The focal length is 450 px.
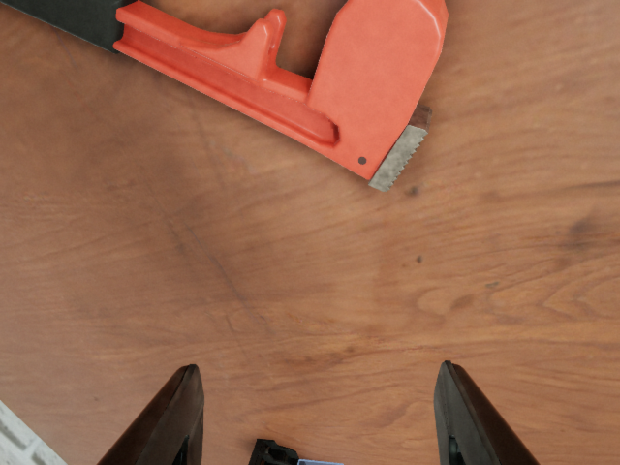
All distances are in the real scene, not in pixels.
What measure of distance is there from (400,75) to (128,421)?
363 mm

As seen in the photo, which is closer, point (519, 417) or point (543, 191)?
point (543, 191)

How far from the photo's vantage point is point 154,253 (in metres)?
0.250

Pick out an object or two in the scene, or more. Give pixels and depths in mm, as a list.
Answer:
- red pipe wrench (367, 126): 155 mm

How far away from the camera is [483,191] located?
0.592 ft

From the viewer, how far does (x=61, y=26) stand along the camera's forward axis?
16.7cm

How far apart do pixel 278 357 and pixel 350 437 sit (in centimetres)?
8.4

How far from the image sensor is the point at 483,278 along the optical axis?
0.205 metres

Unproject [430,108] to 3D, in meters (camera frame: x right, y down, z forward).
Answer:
(0.044, -0.046, 0.167)

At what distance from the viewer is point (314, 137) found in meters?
0.170

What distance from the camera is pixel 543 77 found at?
0.497 feet

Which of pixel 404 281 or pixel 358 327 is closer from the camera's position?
pixel 404 281

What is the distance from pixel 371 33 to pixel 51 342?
12.63 inches

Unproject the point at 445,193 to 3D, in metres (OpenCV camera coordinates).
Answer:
(0.055, -0.016, 0.185)

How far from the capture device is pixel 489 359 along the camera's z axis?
233 millimetres

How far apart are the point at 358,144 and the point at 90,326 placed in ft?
0.796

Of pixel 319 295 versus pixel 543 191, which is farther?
pixel 319 295

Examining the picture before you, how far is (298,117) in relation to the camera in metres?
0.169
